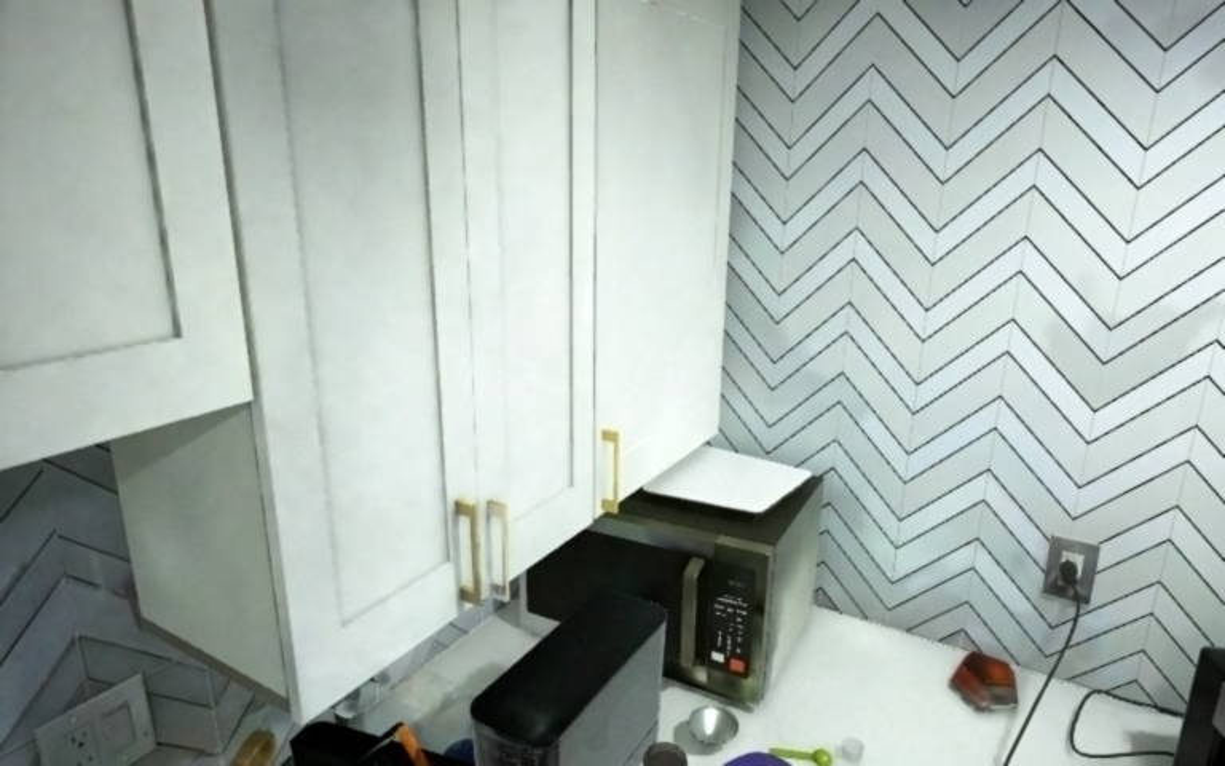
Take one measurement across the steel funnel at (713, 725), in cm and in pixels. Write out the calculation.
Real size ~ 8.9 cm
Edges: (689, 725), (738, 725)
Apparent size = 738 - 689 = 49 px
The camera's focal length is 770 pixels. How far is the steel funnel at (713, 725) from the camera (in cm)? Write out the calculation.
Distance = focal length * real size / apparent size = 770 * 8.9 / 49 = 139.9 cm
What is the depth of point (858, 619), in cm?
170.3
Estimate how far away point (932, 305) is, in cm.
147.0
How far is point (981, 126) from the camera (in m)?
1.357
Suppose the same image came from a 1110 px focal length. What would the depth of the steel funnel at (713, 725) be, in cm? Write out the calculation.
Distance = focal length * real size / apparent size = 1110 * 8.9 / 49 = 201.6 cm
